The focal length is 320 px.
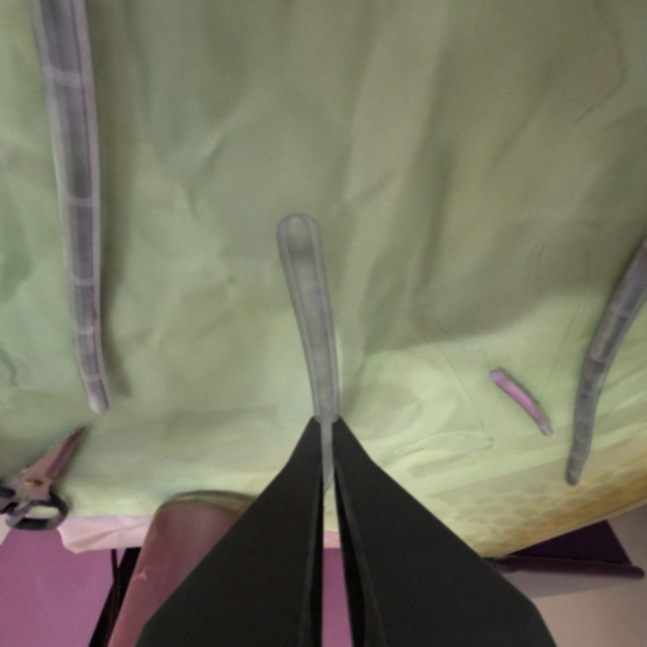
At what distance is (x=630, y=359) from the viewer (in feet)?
0.469

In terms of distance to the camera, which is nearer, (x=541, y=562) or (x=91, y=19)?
(x=91, y=19)

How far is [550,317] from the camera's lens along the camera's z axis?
124 mm

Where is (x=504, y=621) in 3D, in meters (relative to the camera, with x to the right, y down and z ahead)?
(0.021, 0.034, 0.037)

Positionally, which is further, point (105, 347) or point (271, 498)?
point (105, 347)

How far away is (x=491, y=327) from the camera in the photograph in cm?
12.7

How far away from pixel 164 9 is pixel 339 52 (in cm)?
3.5

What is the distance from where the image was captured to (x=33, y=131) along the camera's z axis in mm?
77

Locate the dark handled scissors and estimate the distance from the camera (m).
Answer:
(27,478), 0.199 m

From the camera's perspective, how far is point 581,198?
0.092 m

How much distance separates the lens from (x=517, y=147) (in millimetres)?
82

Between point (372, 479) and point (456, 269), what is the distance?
7.3 centimetres

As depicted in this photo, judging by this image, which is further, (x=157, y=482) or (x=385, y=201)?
(x=157, y=482)

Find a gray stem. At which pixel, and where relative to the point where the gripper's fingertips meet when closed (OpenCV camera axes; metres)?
(634, 300), offset (0.104, -0.045, -0.004)

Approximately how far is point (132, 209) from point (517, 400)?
0.561ft

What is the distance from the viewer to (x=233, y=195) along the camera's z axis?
0.089 meters

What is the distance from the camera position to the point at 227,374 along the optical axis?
0.473 feet

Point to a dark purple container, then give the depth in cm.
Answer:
(515, 568), 36.8 cm

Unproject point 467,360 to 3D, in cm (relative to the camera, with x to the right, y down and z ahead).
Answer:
(6.3, 1.6, 14.1)
